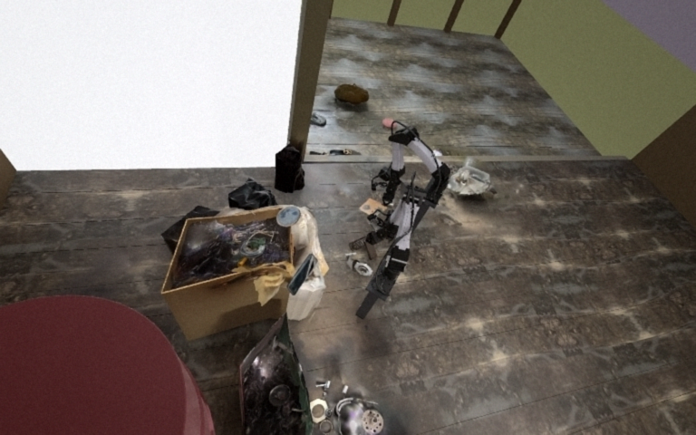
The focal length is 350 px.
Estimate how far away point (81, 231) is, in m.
1.807
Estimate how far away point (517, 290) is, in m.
2.186
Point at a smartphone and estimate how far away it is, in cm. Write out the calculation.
Location: (307, 265)
Edge pixels: (290, 291), (314, 255)
Size in pixels = sqrt((314 - 290)**2 + (291 - 255)**2) = 43 px
Actual size ~ 18.1 cm
Distance from the camera = focal length * actual size / size in pixels = 350 * 18.1 / 43 = 147.3 cm
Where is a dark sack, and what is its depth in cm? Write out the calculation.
Location: (284, 180)
Edge pixels: (289, 139), (289, 193)
Size in pixels = 193 - 139 = 54 px
Actual size ~ 33.2 cm
Distance from the camera = focal length * actual size / size in pixels = 350 * 33.2 / 54 = 215.2 cm
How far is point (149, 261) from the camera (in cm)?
179.2
